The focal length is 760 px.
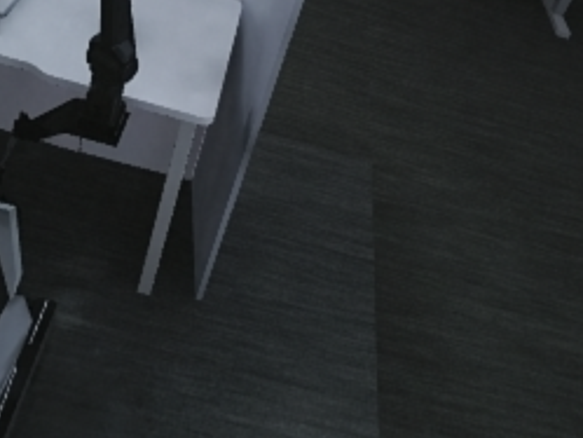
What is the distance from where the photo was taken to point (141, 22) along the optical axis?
1941mm

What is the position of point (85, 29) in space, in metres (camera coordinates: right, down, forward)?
(-0.518, -0.472, 1.847)

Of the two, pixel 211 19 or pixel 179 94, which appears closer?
pixel 179 94

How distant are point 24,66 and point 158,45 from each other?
13.57 inches

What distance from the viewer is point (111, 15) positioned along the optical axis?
139.5 cm

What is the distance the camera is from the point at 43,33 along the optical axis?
70.19 inches

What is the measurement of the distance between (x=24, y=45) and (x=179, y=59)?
373mm

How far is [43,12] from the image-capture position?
1844mm

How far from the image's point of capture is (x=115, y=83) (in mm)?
1524

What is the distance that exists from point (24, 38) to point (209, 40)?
475 millimetres

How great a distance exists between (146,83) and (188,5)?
409mm

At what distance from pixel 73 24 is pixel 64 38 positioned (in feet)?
0.23

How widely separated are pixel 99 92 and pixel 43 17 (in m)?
0.46

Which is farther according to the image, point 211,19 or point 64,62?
point 211,19

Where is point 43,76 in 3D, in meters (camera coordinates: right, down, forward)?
(-0.569, -0.324, 1.692)

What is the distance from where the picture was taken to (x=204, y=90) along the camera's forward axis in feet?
5.95

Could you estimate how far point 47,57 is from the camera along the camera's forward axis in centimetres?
172.5

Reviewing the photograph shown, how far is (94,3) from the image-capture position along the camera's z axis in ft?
6.36

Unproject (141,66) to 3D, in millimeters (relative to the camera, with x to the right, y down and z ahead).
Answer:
(-366, -367, 1805)

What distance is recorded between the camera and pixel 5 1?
1.81 meters
